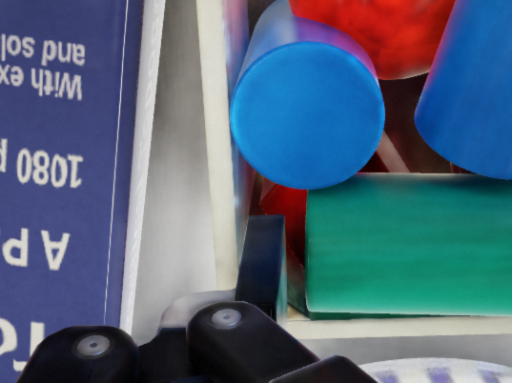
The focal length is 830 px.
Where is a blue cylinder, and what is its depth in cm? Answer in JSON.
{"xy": [318, 115], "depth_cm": 15.8}
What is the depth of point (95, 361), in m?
0.112
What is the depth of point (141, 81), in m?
0.186
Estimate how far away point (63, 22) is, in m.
0.173
